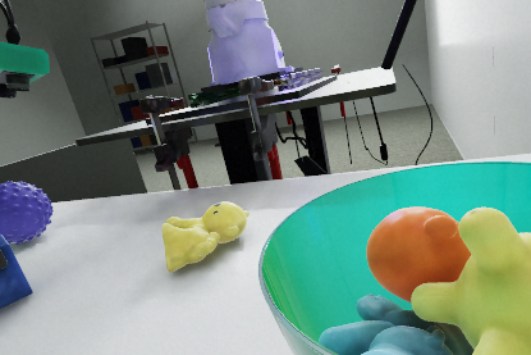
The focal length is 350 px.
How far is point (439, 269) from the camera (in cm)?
12.9
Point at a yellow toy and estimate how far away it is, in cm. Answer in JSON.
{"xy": [216, 218], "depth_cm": 33.7}
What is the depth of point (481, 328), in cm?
10.2
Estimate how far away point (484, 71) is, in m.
1.570
